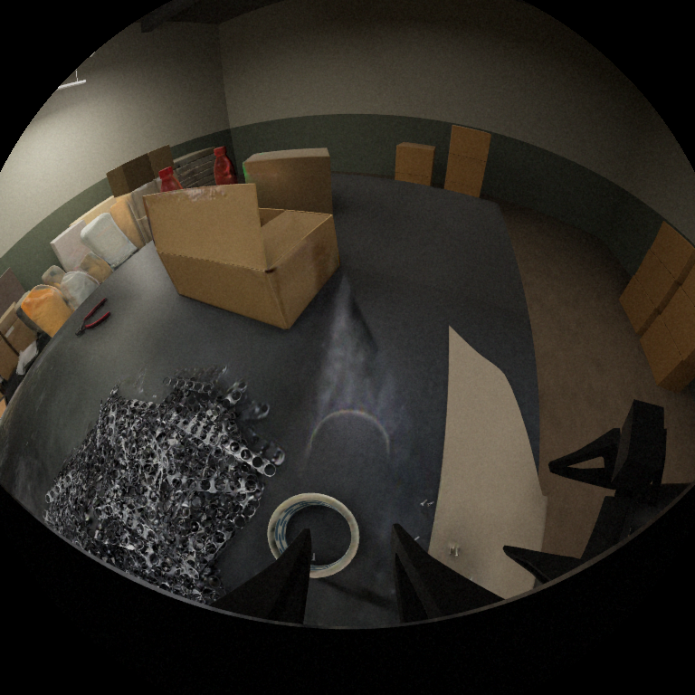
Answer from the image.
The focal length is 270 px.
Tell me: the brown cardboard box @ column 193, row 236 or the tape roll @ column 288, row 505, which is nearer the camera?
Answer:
the tape roll
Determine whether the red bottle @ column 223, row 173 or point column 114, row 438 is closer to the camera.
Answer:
point column 114, row 438
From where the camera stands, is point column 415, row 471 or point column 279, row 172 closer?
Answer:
point column 415, row 471
